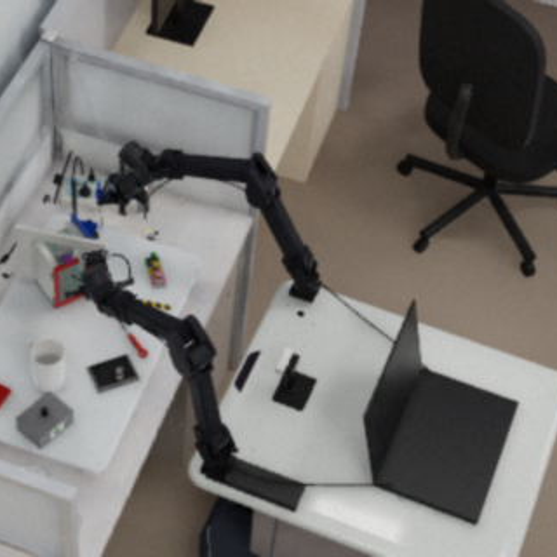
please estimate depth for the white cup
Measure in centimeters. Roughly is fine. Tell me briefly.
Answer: The distance between the lens and the white cup is 346 cm.
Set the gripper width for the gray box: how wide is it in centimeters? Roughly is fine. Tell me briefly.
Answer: The span of the gray box from edge to edge is 12 cm.
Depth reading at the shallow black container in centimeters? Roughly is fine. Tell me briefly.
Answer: The range from the camera to the shallow black container is 357 cm.
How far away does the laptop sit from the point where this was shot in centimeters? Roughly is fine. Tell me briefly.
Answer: Along the camera's viewing axis, the laptop is 348 cm out.
